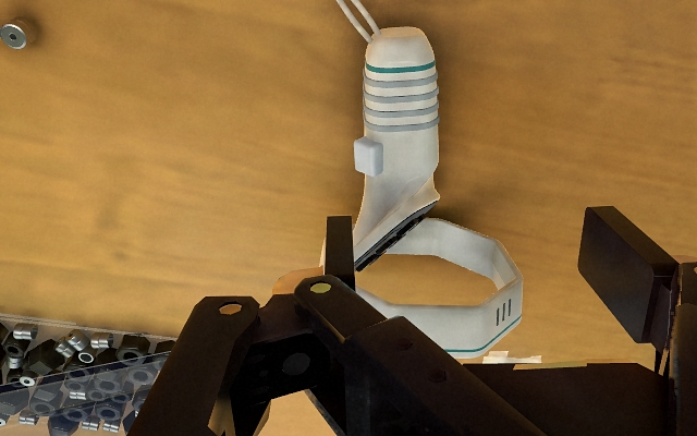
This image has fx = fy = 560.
The camera is separated from the white vr controller at (399,156) by 23.3 cm.
The camera is separated from the black hexagonal nut at (40,365) by 32.3 cm.
The camera is separated from the small nut at (12,349) by 32.9 cm.
The camera is separated from the point at (603,122) by 26.8 cm.
The camera is separated from the point at (628,131) by 27.1 cm.
The camera is separated from the point at (258,20) by 23.5 cm.
The distance between the camera and the point at (22,336) comes out to 32.0 cm.
The point at (112,7) is at a depth of 23.0 cm.
